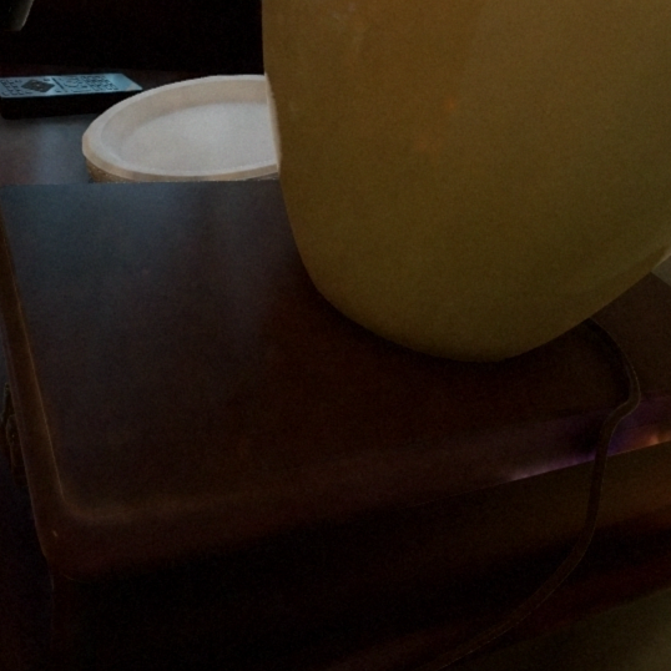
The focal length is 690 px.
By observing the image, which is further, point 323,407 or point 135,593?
point 323,407

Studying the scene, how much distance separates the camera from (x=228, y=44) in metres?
0.904

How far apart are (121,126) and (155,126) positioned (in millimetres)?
36

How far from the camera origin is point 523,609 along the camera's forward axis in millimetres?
337

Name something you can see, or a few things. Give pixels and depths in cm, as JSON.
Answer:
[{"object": "lamp power cord", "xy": [488, 634], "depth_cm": 34.1}, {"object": "black remote control", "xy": [30, 99], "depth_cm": 66.7}]

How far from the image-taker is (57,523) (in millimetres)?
214

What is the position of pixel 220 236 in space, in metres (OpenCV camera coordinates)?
(-0.063, -0.054, 0.364)

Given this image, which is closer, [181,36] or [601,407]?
[601,407]

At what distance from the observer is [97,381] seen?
0.260m

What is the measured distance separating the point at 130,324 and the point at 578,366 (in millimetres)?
213

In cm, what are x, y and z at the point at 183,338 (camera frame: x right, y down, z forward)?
(-6.6, 0.1, 29.2)

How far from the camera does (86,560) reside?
213 mm

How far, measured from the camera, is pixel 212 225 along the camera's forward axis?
0.372 metres

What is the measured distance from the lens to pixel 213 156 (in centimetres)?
62.3

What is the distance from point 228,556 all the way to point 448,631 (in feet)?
0.525

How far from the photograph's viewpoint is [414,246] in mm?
261

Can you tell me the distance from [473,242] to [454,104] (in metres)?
0.054

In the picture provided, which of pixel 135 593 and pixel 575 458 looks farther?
pixel 575 458
